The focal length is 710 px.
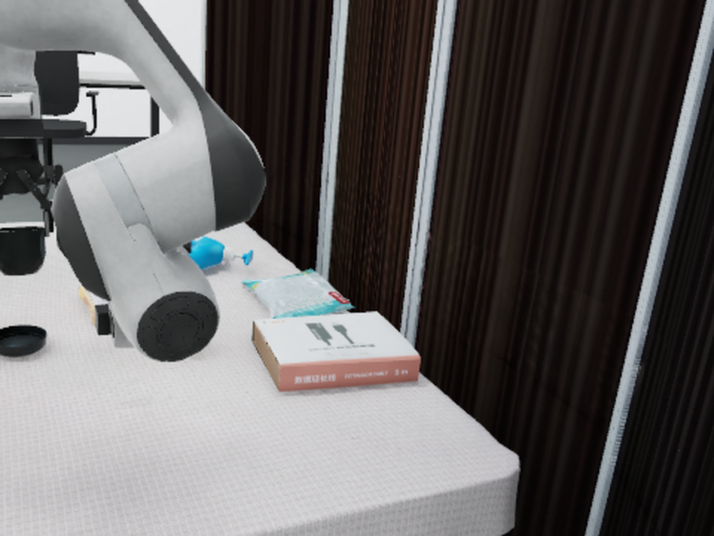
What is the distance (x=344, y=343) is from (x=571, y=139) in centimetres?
45.9

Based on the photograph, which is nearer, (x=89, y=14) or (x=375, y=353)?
(x=89, y=14)

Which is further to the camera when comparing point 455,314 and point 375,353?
point 455,314

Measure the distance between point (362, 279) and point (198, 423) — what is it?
856mm

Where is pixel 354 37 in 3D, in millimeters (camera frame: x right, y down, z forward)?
(-6, -551, 1695)

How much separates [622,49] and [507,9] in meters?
0.23

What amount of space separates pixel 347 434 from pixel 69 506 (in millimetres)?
342

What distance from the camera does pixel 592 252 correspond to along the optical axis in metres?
1.07

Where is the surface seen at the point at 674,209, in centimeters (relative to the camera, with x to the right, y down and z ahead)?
(41.1, -7.6, 93.5)

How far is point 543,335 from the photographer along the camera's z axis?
1.17 metres

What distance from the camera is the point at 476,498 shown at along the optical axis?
83.8 cm

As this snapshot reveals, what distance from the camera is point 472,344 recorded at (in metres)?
1.31

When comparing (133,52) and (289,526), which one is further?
(289,526)

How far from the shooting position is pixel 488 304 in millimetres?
1266

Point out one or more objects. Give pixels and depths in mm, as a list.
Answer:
- black dice cup base tray [8,340]: 1057 mm
- white cardboard box [286,358]: 1000 mm

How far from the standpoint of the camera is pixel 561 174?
1.10 metres

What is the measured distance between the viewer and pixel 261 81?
1931 millimetres

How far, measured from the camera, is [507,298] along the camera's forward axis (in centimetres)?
122.3
